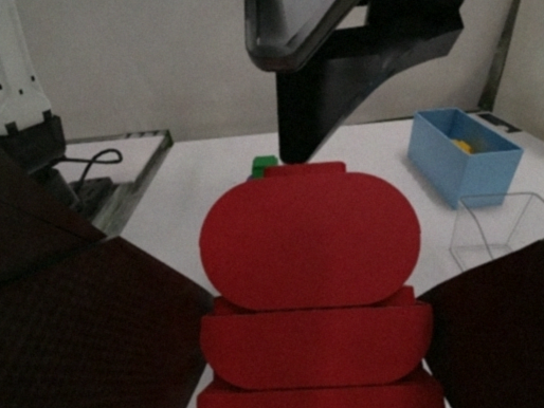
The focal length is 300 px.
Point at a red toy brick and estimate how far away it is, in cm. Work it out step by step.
Position in the image: (324, 225)
Endpoints: (199, 241), (420, 229)
Size in pixels = √((420 − 199)² + (241 − 229)²) = 221 px
Real size ≈ 6.3 cm
Depth = focal length × real size / size in pixels = 300 × 6.3 / 221 = 8.6 cm
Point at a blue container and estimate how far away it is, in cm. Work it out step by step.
Position in the image: (446, 179)
Endpoints: (437, 191), (479, 122)
Size in pixels = √((479 − 437)² + (191 − 122)²) = 81 px
Real size ≈ 12.0 cm
Depth = focal length × real size / size in pixels = 300 × 12.0 / 81 = 44.4 cm
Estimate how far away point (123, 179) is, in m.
0.499
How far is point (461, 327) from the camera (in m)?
0.068
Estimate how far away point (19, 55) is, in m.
0.276
